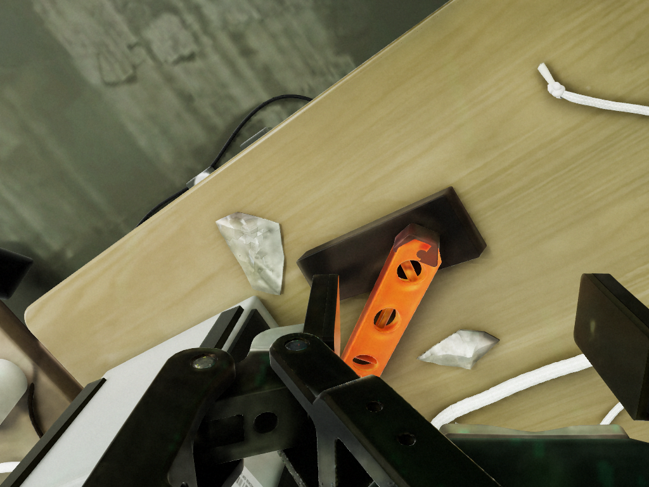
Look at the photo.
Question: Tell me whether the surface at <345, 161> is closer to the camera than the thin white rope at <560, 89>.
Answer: nope

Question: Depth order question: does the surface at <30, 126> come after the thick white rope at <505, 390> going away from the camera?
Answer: yep

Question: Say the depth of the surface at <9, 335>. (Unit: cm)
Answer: 66.1 cm

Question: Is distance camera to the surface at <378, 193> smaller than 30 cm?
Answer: nope

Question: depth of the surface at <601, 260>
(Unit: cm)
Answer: 48.3 cm

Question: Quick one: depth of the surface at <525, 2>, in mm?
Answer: 412 mm

